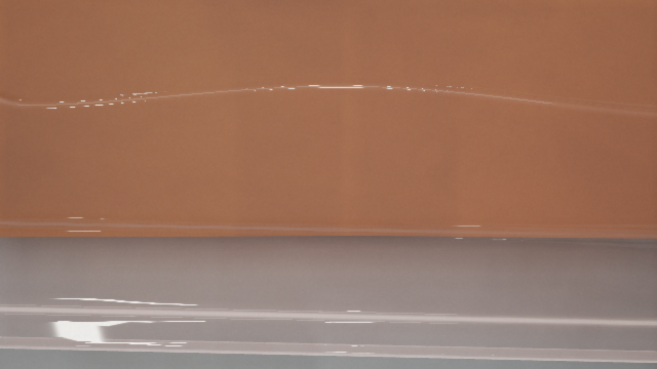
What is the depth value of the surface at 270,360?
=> Approximately 4.8 inches
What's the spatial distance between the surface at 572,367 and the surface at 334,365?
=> Approximately 1.5 inches
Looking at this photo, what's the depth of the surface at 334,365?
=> Approximately 4.8 inches
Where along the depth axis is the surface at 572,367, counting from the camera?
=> Approximately 4.8 inches
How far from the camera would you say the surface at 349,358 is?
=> Approximately 4.8 inches
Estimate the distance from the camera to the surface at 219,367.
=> Approximately 4.8 inches
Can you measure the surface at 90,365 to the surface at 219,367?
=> Approximately 0.8 inches
